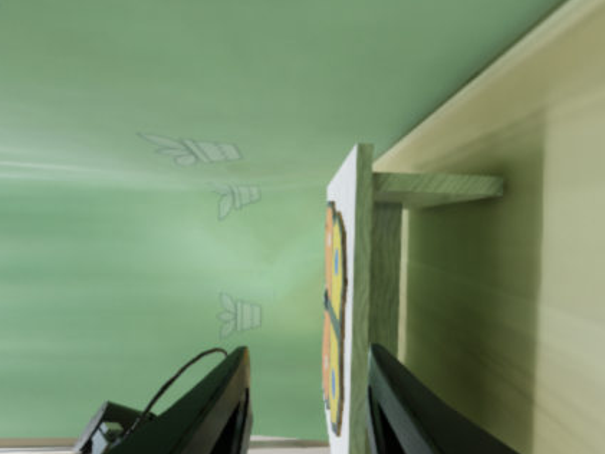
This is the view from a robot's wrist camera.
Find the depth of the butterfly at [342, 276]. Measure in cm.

18.4 cm

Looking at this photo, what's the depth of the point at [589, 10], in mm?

123 mm

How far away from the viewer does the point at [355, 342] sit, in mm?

164 mm

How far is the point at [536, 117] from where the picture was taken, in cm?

15.1 cm

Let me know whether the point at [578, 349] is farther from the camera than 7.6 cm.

Yep

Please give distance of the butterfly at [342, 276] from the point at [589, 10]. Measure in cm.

18.1 cm

